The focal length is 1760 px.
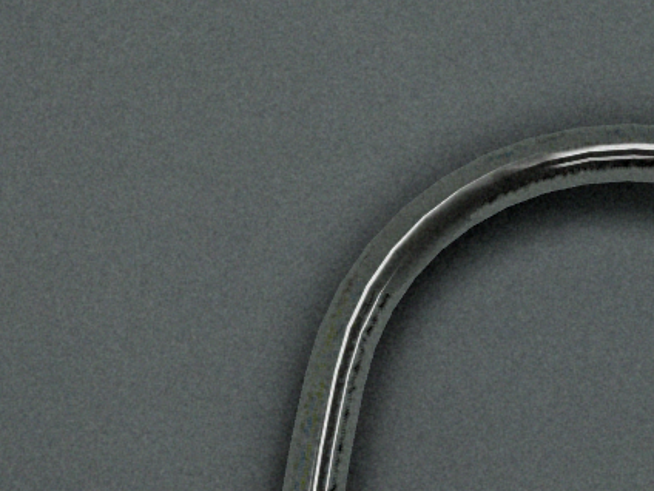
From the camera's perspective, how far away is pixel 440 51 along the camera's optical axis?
0.496 feet

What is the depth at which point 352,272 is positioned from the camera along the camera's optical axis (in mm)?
133

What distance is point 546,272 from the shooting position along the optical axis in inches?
5.62

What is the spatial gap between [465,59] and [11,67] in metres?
0.039

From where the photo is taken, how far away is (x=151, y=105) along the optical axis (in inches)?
5.84

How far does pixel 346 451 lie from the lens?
128 millimetres

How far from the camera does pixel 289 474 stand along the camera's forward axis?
0.127 m

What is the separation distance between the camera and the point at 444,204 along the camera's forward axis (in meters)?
0.135

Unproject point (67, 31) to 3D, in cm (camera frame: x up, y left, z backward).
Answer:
(1.8, 2.2, -15.1)

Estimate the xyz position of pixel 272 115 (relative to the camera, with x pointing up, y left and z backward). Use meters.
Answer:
(0.011, 0.005, -0.148)

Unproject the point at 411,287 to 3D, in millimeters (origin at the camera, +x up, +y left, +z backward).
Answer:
(-3, -7, -142)

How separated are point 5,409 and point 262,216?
0.026 metres

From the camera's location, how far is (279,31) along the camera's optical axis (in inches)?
5.97

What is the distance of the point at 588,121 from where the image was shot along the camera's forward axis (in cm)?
14.9

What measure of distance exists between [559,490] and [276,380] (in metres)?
0.023

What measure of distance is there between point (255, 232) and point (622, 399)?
0.105 feet
